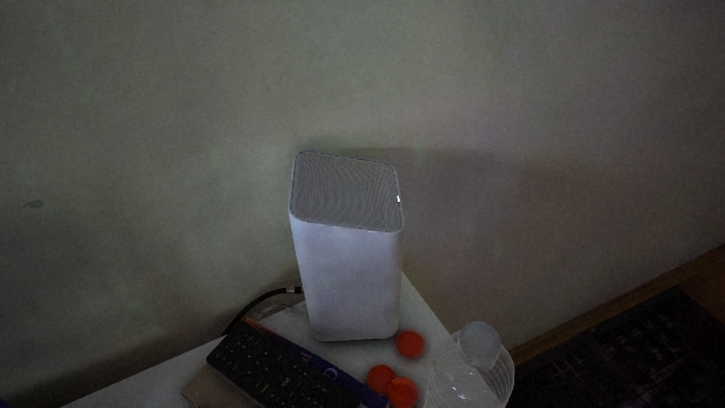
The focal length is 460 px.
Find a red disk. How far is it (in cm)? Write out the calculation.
Pixel: (406, 387)
Endpoints: (387, 392), (418, 392)
Size in the image = 418 - 387 = 31 px
True size ≈ 3.3 cm
Depth = focal length · true size / size in the image = 460 · 3.3 / 31 = 49.0 cm
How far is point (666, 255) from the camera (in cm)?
121.6
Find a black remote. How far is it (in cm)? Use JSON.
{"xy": [267, 373], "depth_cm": 45.9}
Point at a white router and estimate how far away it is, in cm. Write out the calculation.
Pixel: (363, 272)
Endpoints: (294, 246), (402, 246)
Size in the image = 402 - 294 = 108 px
True size ≈ 10.0 cm
Depth = focal length · true size / size in the image = 460 · 10.0 / 108 = 42.6 cm
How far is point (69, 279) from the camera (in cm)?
45.5
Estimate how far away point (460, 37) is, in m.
0.477
